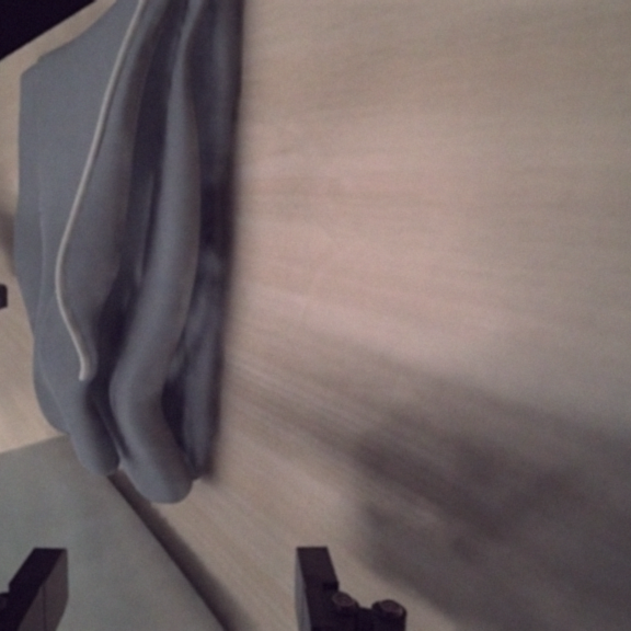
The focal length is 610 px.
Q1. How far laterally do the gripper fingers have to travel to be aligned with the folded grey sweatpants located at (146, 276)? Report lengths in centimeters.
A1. left by 1.6 centimeters

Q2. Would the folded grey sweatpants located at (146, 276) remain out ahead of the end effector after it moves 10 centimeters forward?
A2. nope

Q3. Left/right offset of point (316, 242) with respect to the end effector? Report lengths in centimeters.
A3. right by 3.6 centimeters

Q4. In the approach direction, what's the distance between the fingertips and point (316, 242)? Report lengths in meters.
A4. 0.018 meters

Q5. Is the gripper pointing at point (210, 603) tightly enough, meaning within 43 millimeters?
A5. nope

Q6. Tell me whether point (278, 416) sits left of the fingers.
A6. nope

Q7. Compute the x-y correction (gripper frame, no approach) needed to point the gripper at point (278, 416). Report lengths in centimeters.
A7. right by 2.8 centimeters and up by 3.2 centimeters

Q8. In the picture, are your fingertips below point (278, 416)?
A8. yep

